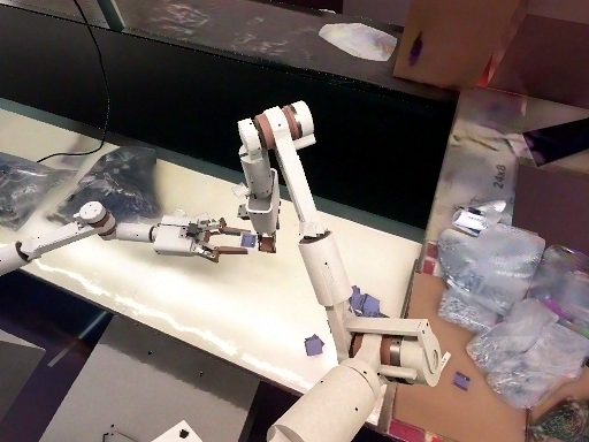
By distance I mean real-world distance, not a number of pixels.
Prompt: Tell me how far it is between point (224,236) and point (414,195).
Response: 530 millimeters.

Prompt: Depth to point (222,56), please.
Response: 1262 millimeters.

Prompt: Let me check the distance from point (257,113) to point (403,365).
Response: 908 millimeters.

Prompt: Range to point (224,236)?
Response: 913 millimeters.

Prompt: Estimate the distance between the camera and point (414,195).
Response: 958 millimeters.

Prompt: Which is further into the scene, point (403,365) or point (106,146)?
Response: Point (106,146).

